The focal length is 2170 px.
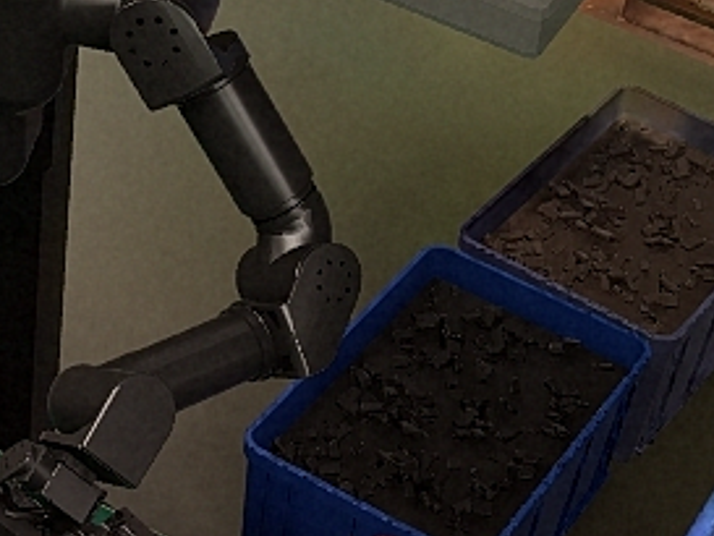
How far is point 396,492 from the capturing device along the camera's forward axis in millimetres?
3266

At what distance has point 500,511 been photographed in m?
3.266

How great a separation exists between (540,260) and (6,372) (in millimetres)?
1310

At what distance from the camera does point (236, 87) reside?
6.969ft

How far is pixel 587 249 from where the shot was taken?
12.393 ft

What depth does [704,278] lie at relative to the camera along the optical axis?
12.260 ft

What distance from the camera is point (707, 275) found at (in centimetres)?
374.1

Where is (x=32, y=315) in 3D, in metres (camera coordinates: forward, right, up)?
(2.581, -0.387, -0.056)

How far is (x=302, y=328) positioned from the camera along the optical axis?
213.4cm

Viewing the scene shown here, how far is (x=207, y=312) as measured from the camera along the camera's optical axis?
3905mm

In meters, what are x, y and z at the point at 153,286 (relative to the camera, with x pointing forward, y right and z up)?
(3.940, -0.371, -0.033)

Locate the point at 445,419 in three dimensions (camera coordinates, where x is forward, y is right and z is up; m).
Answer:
(3.403, 0.139, -0.237)

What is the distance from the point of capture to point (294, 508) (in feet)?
10.686

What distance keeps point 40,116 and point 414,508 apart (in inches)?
45.60
